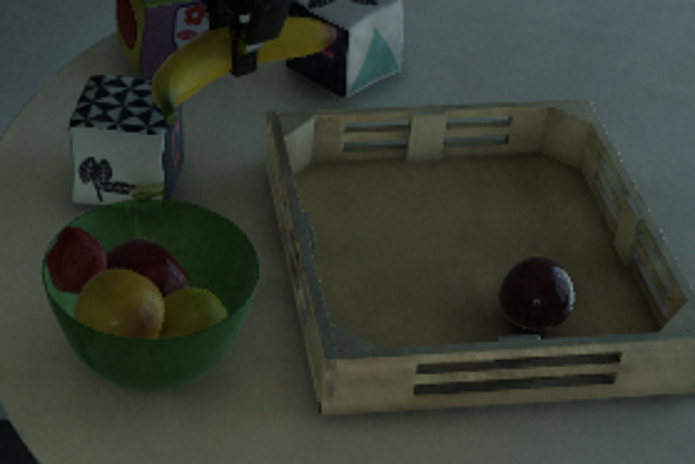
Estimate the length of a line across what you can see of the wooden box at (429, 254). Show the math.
True size ≈ 28.8 cm
Edge pixels: (287, 263), (664, 240)
Size in the image = √((664 − 287)² + (263 − 240)²) = 378 px
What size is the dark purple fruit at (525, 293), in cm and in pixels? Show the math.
True size ≈ 5.4 cm
Edge pixels: (498, 293), (572, 293)
Size in the image = 572 − 498 = 74 px
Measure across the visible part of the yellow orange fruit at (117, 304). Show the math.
True size ≈ 6.0 cm
Edge pixels: (75, 304), (164, 304)
Size in the image = 164 − 75 = 89 px
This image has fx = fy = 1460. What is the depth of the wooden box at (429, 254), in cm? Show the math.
Depth = focal length × true size ÷ size in the image = 1460 × 28.8 ÷ 378 = 111.2 cm
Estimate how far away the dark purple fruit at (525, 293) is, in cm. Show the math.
Depth = focal length × true size ÷ size in the image = 1460 × 5.4 ÷ 74 = 106.5 cm
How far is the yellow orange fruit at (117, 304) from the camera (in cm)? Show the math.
Depth = focal length × true size ÷ size in the image = 1460 × 6.0 ÷ 89 = 98.4 cm
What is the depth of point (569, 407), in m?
1.04
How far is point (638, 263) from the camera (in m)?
1.15
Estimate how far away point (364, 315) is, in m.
1.11
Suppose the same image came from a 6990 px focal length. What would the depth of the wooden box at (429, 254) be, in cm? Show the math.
Depth = focal length × true size ÷ size in the image = 6990 × 28.8 ÷ 378 = 532.6 cm
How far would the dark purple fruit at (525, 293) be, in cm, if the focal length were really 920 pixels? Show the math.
Depth = focal length × true size ÷ size in the image = 920 × 5.4 ÷ 74 = 67.1 cm
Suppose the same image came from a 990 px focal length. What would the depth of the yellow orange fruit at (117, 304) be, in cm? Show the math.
Depth = focal length × true size ÷ size in the image = 990 × 6.0 ÷ 89 = 66.7 cm
